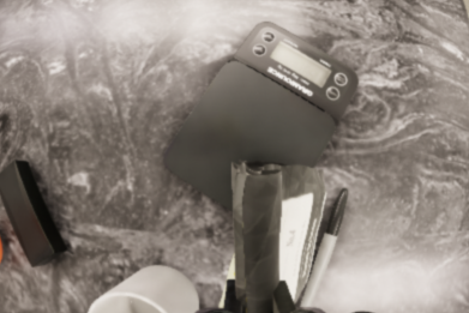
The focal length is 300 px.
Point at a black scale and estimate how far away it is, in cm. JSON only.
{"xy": [234, 119], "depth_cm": 27.7}
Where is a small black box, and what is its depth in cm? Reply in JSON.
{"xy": [25, 215], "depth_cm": 26.0}
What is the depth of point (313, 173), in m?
0.189
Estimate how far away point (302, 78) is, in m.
0.298
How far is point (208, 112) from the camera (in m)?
0.278
